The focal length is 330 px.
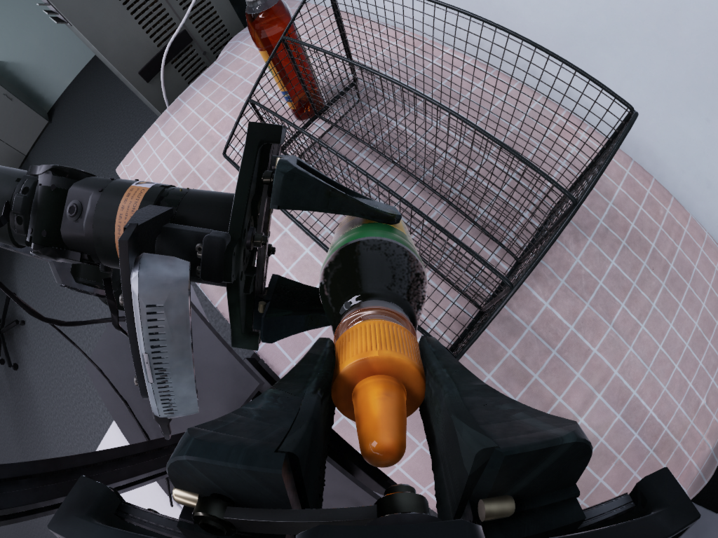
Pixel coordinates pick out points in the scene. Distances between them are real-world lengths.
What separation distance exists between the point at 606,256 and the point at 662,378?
0.200 meters

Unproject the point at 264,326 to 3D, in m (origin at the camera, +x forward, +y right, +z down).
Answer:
(0.183, -0.054, 0.033)

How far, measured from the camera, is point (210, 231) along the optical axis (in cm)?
15.6

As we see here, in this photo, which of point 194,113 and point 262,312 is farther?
point 194,113

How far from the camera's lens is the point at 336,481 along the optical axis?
342 mm

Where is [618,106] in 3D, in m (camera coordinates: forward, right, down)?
(0.344, 0.386, -0.241)

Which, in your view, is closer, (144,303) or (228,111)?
(144,303)

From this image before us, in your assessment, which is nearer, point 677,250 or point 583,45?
point 583,45

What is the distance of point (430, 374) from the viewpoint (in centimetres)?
8.9

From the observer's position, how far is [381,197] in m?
0.449

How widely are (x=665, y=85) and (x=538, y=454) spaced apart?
50.2 centimetres

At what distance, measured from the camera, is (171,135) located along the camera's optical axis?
570 millimetres

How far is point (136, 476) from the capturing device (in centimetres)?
18.4

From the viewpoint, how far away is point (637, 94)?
11.84 inches

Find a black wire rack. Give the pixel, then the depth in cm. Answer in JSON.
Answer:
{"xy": [500, 294], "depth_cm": 26.9}

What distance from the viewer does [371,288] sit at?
12.8cm

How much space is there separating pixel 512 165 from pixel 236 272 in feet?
1.358

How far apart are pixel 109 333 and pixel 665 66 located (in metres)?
0.913
